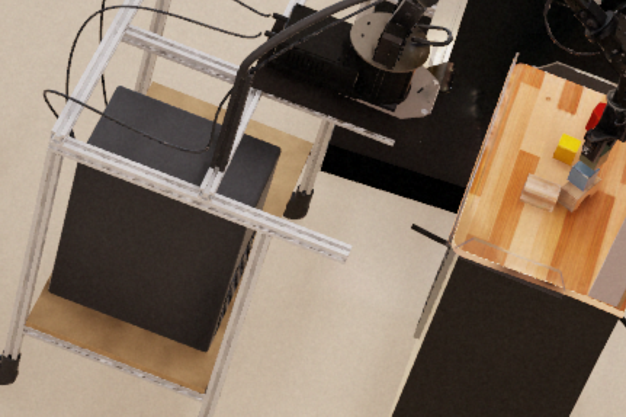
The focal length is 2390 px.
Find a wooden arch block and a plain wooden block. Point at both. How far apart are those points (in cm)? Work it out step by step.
Wooden arch block: at (570, 202), depth ≈ 335.0 cm
Plain wooden block: at (532, 188), depth ≈ 333.2 cm
Offset across the image ≈ 5.7 cm
Depth offset = 335.0 - 333.2 = 1.8 cm
Distance = √(offset across the image² + depth offset²) = √(5.7² + 1.8²) = 6.0 cm
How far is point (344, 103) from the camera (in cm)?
331.9
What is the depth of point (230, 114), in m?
3.110
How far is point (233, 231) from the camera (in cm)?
329.1
